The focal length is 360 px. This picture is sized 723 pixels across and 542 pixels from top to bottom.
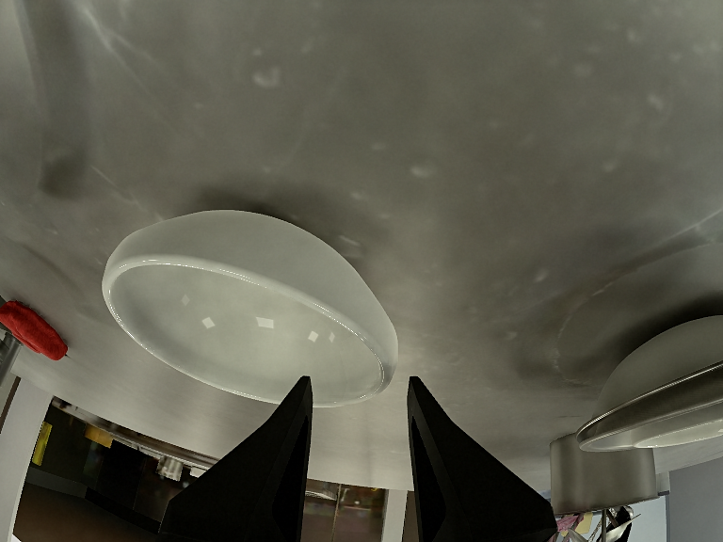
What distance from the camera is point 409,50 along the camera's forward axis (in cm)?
8.5

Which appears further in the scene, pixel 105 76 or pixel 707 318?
pixel 707 318

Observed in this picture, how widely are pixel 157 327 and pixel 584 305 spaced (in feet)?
0.713

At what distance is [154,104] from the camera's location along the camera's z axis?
0.104m

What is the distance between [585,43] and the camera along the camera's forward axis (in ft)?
0.235

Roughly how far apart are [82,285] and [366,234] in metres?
0.236

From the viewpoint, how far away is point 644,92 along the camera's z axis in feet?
0.251

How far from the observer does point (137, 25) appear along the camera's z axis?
80 mm

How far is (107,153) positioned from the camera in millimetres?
122

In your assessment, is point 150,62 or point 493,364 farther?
point 493,364

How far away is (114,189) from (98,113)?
0.140 feet

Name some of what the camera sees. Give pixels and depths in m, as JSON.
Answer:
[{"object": "steel bowl", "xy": [694, 346], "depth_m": 0.130}, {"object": "white bowl", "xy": [313, 313], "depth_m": 0.178}, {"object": "red towel", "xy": [37, 330], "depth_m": 0.306}]

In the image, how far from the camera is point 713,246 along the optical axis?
11.3 cm

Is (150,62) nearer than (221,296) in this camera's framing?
Yes

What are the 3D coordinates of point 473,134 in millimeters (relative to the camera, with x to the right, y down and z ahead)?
(35, -43, 102)

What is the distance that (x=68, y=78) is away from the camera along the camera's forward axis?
3.64 inches

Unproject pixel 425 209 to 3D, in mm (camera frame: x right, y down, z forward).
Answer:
(23, -23, 130)

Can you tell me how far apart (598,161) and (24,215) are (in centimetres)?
31.3
